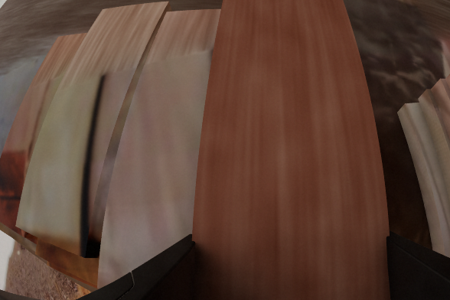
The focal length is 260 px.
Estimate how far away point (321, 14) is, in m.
0.129
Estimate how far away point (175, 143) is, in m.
0.135
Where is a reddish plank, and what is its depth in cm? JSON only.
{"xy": [282, 76], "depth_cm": 11.1}
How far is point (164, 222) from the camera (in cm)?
11.9
